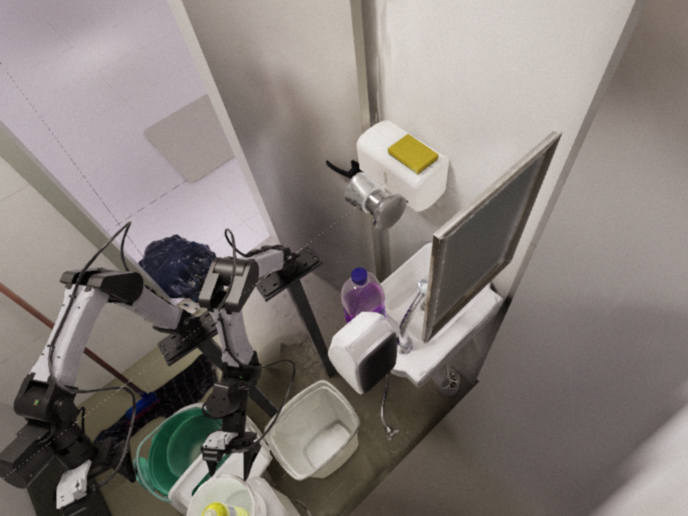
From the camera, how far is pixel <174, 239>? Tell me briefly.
Estimated at 2.45 meters.
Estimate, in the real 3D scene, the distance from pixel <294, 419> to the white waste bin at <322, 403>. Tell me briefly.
~0.14 meters
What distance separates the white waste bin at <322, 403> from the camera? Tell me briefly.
The white waste bin at <322, 403> sits about 1.80 meters away.
